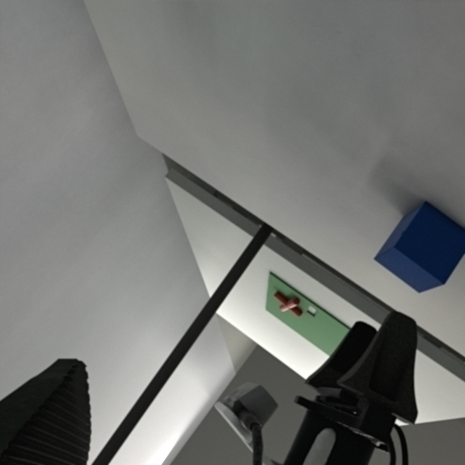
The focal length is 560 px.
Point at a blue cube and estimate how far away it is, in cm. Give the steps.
Pixel: (428, 262)
Edge pixels: (402, 280), (448, 216)
Apparent size = sqrt((448 - 402)^2 + (280 - 216)^2) = 79 px
Actual size ≈ 6.7 cm
Depth = focal length * actual size / apparent size = 560 * 6.7 / 79 = 47.5 cm
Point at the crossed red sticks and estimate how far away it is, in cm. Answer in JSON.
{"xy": [293, 303], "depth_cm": 95.6}
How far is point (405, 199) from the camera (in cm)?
47.2
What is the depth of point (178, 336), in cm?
182.1
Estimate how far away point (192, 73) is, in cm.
53.9
